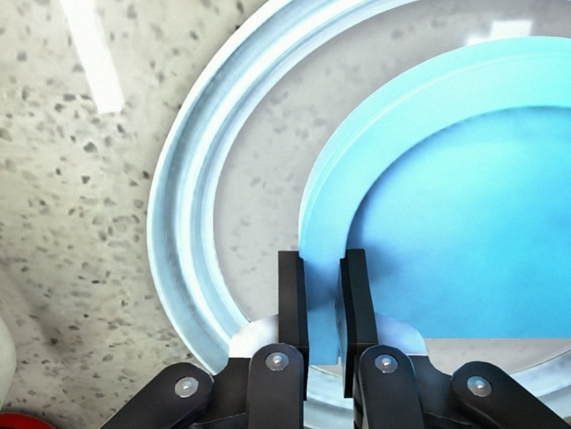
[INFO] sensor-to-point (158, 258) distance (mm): 170
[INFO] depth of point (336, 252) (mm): 152
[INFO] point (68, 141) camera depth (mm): 164
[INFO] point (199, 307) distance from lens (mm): 192
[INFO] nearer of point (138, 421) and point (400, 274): point (138, 421)
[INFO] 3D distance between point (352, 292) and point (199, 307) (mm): 70
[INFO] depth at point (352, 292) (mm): 142
